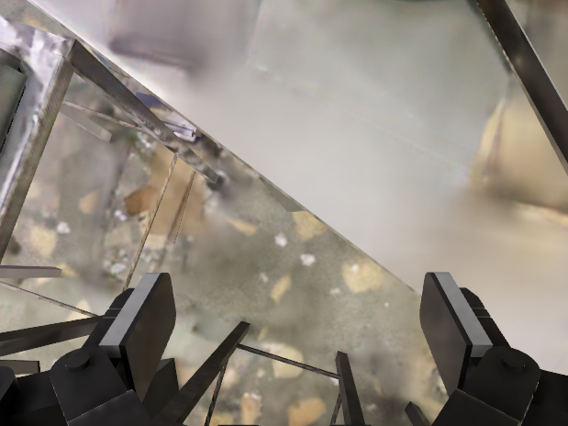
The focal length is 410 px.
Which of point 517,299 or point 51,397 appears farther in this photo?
point 517,299

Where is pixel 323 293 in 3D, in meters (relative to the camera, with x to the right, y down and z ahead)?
(0.102, 0.204, 1.035)

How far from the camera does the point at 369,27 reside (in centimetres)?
22.5

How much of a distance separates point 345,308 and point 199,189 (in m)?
0.48

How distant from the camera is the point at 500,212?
0.700 ft

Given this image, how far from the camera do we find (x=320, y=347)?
1.03 meters

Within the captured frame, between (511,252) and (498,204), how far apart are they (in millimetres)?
26

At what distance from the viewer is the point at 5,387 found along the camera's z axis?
0.09m

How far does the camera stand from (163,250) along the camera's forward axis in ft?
3.52

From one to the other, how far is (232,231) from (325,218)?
85.7 cm

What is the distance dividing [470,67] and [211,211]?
90.0cm

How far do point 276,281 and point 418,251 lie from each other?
849 mm

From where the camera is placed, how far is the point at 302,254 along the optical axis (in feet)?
3.43

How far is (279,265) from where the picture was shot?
1.05m

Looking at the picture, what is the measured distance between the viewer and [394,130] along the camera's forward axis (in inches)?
8.68

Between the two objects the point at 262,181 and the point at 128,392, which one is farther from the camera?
the point at 262,181

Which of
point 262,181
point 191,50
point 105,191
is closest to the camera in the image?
point 191,50

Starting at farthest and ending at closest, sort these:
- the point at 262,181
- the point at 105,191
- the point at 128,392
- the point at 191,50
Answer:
the point at 105,191, the point at 262,181, the point at 191,50, the point at 128,392

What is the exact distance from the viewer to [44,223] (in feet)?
3.62

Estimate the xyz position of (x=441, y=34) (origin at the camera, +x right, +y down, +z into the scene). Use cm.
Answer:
(8.6, -9.6, 22.1)

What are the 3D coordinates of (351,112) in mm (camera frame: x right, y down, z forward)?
(37, -54, 223)

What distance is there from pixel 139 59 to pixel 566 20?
232 millimetres
